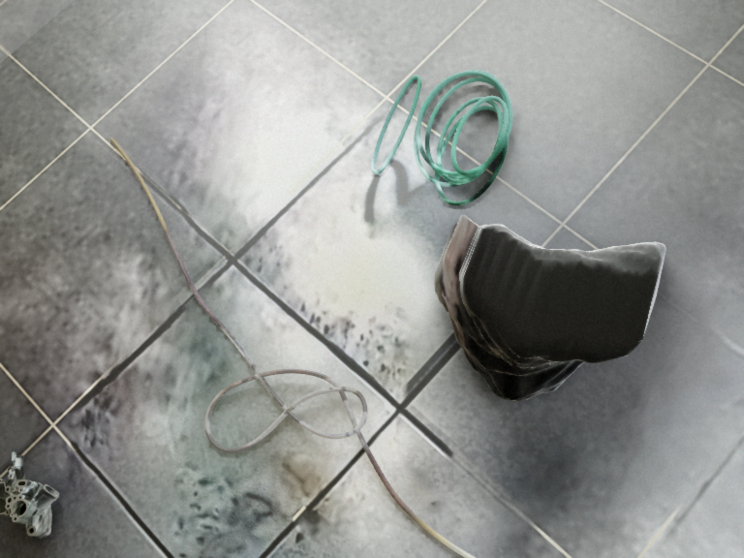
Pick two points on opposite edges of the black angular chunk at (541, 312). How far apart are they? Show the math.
Real size ≈ 22.6 cm
Edge pixels: (530, 398), (551, 248)
Size in pixels = sqrt((551 - 530)^2 + (398 - 248)^2) = 151 px
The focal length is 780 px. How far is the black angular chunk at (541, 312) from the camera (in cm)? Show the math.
Distance = focal length * real size / size in pixels = 780 * 22.6 / 151 = 116.7 cm
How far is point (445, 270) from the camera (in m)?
1.267
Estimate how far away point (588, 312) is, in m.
1.063
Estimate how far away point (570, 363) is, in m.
1.185
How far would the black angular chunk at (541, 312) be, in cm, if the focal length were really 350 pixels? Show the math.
Distance = focal length * real size / size in pixels = 350 * 22.6 / 151 = 52.4 cm
